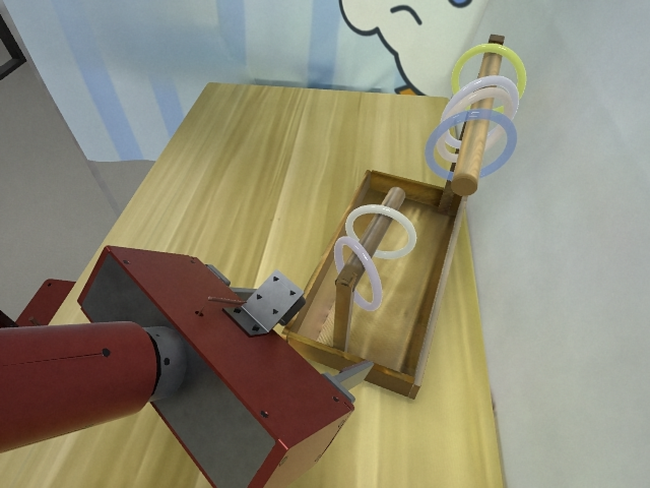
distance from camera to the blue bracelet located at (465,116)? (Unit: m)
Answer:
0.302
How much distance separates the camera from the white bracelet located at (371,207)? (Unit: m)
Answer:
0.375
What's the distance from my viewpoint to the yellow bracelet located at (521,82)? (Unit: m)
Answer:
0.378
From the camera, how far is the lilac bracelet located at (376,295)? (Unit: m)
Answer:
0.334
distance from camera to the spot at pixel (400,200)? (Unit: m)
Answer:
0.398
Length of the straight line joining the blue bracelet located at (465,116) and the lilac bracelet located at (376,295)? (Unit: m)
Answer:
0.157
